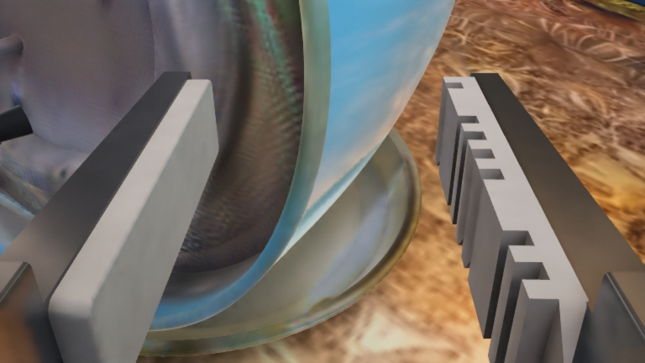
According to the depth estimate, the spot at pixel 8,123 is 11.0 cm from the camera.
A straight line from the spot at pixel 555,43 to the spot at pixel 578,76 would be 4.0 cm long.
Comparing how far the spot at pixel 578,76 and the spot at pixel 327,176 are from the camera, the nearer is the spot at pixel 327,176.
